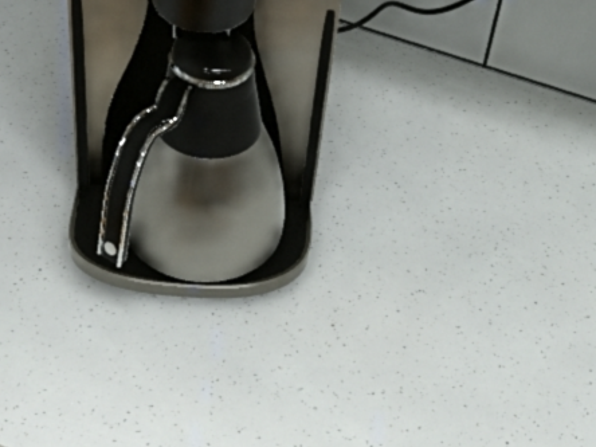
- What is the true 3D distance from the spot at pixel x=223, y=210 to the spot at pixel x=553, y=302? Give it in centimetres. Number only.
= 31.4
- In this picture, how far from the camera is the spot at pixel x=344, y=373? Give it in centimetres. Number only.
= 106.0
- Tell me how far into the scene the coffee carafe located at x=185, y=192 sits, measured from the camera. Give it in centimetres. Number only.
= 103.5
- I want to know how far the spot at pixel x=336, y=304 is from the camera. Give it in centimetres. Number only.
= 111.4
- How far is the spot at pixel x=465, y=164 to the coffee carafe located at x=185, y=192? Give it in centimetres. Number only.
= 34.0
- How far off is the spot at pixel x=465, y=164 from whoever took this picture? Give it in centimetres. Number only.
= 126.0
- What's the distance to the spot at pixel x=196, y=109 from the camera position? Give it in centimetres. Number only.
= 100.0
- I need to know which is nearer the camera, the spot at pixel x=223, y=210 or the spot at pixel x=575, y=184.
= spot at pixel x=223, y=210
